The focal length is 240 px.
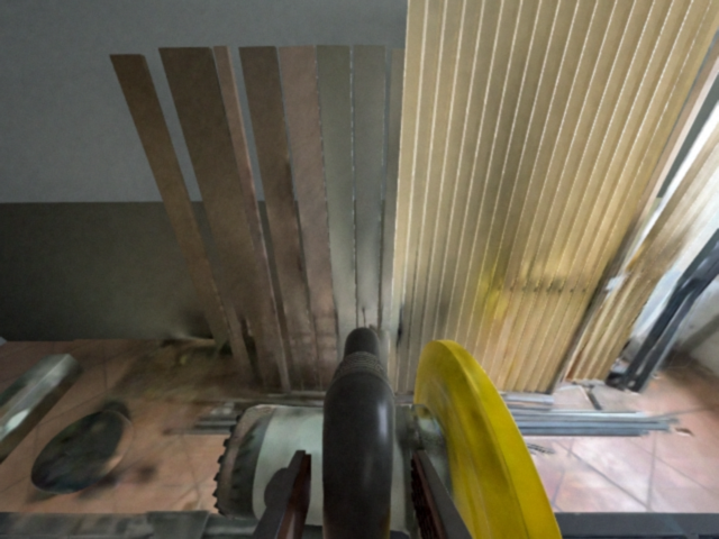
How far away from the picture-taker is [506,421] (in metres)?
0.174

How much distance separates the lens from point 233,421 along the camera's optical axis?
4.757 feet

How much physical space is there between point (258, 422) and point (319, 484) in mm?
91

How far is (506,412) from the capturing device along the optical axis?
17.9 centimetres

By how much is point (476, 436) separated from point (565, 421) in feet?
6.103

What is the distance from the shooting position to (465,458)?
0.199 meters

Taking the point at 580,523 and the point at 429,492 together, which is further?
the point at 580,523

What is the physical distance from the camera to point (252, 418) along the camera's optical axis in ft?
0.896

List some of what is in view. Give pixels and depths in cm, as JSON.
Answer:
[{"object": "steel bars", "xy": [551, 418], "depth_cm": 145.0}, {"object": "rectangular beam", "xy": [39, 399], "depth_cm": 59.6}]

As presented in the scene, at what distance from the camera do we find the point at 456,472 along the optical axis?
0.213 meters

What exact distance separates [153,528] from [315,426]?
1.598ft

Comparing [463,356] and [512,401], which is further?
[512,401]

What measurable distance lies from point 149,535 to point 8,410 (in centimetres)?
44.8

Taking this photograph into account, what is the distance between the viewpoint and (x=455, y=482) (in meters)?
0.215

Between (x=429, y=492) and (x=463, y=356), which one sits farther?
(x=463, y=356)

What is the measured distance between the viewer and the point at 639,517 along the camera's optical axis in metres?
0.456

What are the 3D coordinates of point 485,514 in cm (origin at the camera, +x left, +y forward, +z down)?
(-8.5, 16.2, 16.5)

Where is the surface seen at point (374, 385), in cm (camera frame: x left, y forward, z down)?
(-0.7, 11.6, 5.6)
